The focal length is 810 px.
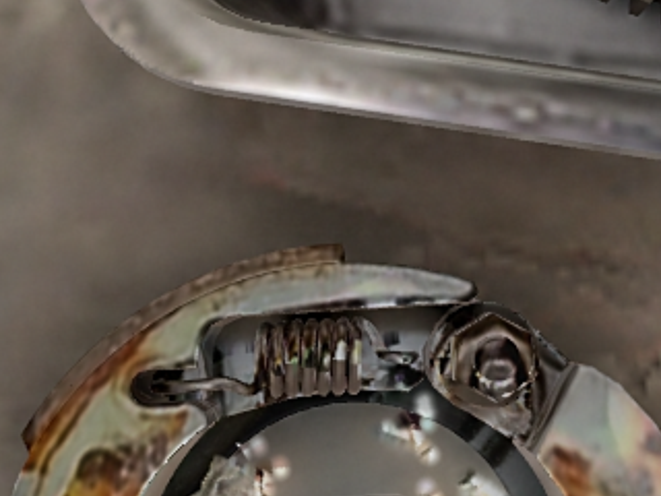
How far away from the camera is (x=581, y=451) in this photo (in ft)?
0.34

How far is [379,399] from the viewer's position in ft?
0.41

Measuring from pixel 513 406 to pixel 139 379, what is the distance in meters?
0.05

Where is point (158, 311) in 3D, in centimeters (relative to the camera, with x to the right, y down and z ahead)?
(-2.2, 0.8, 10.6)

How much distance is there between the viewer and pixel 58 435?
0.10 m

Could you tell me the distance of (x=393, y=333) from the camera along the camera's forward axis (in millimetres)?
115

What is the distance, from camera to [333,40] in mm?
95

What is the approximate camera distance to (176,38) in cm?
9.5

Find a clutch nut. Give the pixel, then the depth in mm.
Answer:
(467,352), 103 mm

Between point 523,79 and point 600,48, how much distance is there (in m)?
0.05

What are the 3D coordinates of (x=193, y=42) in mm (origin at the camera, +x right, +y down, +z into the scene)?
(-16, -24, 95)

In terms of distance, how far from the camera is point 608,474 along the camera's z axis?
0.10m

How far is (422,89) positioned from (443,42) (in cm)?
4.4

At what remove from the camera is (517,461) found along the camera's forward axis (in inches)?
4.90
